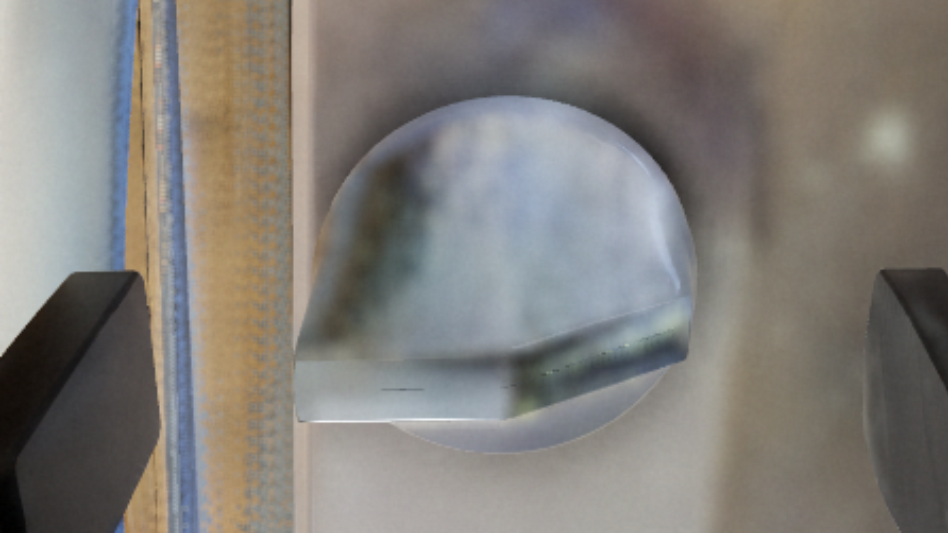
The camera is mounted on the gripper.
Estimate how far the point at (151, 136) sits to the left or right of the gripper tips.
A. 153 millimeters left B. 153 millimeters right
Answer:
A. 153 millimeters left
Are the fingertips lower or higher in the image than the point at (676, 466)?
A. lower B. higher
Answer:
B. higher
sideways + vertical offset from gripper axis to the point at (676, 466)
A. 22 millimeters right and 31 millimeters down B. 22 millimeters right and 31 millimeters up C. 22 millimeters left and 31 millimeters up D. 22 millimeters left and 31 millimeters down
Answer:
A. 22 millimeters right and 31 millimeters down
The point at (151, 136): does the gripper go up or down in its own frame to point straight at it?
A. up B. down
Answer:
B. down
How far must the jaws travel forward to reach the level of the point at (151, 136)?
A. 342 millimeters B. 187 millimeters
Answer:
A. 342 millimeters
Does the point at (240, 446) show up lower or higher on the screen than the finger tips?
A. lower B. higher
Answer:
A. lower
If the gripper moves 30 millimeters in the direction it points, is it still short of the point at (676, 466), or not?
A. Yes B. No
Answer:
B. No
